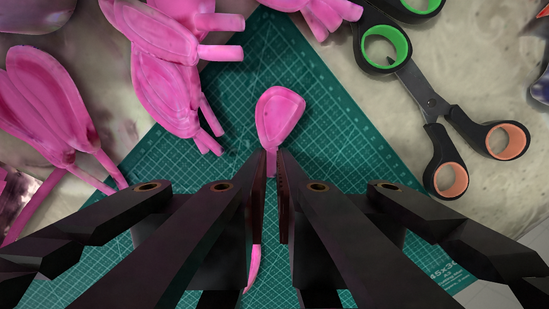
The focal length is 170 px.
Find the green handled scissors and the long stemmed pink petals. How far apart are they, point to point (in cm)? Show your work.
Green handled scissors: pixel (384, 26), depth: about 10.7 cm
Long stemmed pink petals: pixel (40, 97), depth: about 11.5 cm
Difference in the image plane: about 22.6 cm
Depth difference = 11.5 - 10.7 = 0.8 cm
Distance = sqrt(difference in the image plane^2 + depth difference^2) = sqrt(22.6^2 + 0.8^2) = 22.6 cm
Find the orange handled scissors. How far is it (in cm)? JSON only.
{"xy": [452, 115], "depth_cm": 12.4}
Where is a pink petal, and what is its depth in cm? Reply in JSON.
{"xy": [271, 126], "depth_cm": 11.6}
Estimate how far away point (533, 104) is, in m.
0.130
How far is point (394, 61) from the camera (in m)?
0.119
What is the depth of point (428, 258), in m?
0.158
